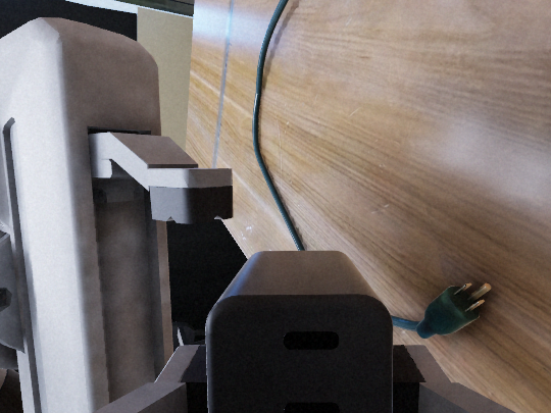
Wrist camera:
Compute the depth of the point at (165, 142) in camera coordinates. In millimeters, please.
approximately 121 mm
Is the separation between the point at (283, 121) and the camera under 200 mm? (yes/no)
no
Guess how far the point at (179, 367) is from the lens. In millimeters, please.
approximately 75 mm
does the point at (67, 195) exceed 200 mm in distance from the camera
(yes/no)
no
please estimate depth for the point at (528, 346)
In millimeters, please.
approximately 210 mm
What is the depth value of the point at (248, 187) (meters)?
approximately 0.573 m
